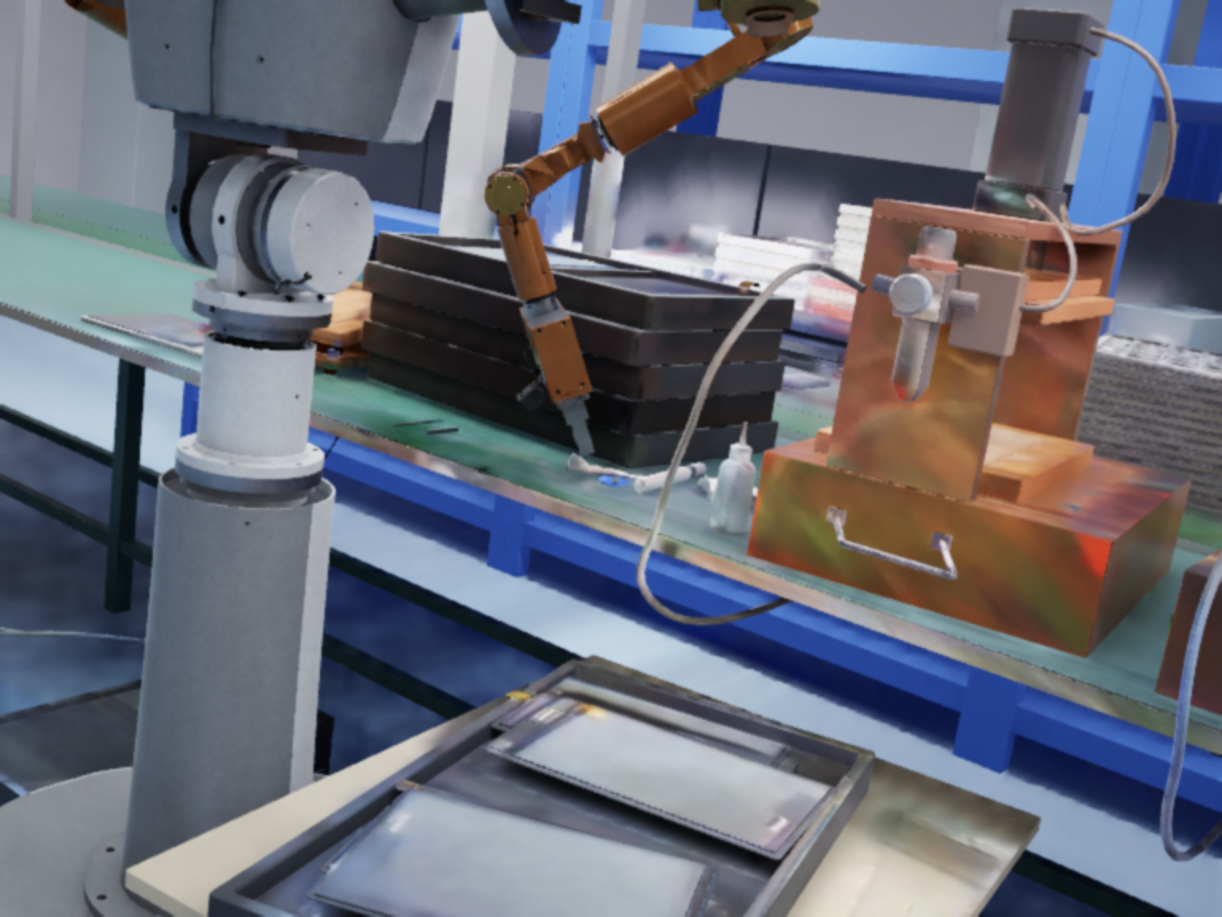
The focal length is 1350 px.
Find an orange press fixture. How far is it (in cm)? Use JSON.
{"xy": [942, 311], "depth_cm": 113.9}
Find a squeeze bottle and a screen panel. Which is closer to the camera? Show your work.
Squeeze bottle: pixel (724, 513), depth ≈ 136.6 cm
Screen panel: pixel (622, 758), depth ≈ 117.0 cm
Depths: 117.0 < 136.6
Closer to the camera: screen panel
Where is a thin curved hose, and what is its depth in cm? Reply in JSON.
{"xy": [661, 610], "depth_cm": 138.3}
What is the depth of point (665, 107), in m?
1.41
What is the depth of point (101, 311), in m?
2.12
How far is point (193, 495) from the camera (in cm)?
124.5
